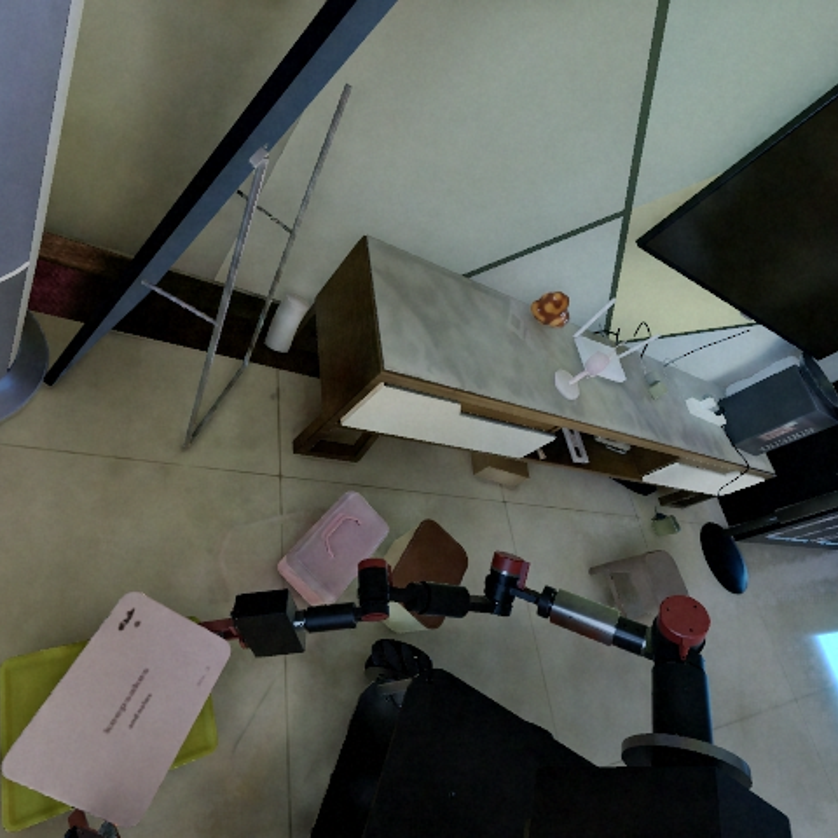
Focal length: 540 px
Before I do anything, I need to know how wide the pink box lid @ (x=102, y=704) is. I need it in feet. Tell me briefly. It measures about 0.6 feet.
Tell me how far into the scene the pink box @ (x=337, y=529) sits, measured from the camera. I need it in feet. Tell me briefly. 4.1 feet from the camera.
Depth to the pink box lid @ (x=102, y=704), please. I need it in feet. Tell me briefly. I'd say 2.5 feet.
